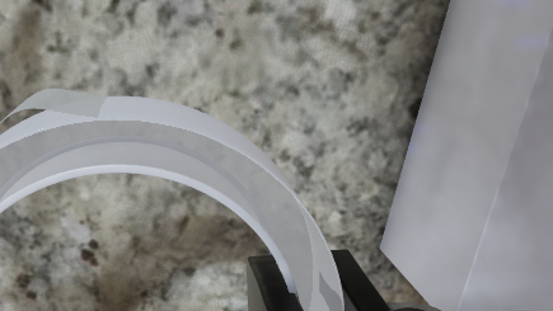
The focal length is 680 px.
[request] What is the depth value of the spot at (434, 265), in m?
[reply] 0.227 metres
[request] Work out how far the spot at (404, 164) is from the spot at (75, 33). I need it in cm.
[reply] 12.9 centimetres
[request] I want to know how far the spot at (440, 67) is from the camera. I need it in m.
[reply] 0.250 metres
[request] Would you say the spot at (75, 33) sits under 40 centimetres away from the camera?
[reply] yes
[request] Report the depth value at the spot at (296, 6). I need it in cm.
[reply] 24.4 centimetres
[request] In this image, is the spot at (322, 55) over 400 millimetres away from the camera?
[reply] no
